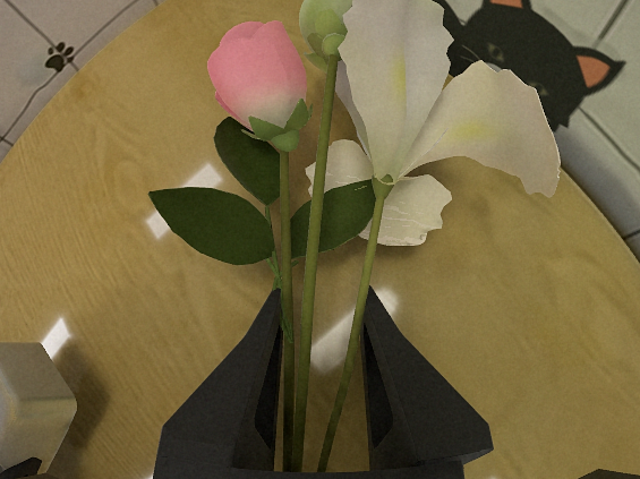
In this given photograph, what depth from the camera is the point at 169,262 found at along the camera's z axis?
184 millimetres

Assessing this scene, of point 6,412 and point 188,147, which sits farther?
point 188,147

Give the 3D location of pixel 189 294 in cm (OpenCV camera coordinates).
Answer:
(-7.6, 3.2, 17.7)

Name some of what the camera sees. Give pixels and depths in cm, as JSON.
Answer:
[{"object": "grey tape dispenser", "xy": [26, 381], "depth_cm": 10.7}]

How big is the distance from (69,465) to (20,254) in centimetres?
18.5

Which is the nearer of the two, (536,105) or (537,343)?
(536,105)

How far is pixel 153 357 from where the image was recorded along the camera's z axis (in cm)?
16.9

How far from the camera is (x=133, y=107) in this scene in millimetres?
224

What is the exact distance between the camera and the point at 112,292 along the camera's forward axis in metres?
0.183

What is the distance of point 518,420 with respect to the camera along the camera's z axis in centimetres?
13.9

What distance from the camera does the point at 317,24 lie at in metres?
0.124

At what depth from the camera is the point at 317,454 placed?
14.7 cm

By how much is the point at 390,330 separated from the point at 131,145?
226mm

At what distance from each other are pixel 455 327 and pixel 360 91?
127mm

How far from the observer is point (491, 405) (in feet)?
0.473

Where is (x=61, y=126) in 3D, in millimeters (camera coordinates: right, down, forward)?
(-254, -115, 235)

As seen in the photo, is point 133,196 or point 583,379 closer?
point 583,379

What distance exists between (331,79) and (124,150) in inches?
7.08
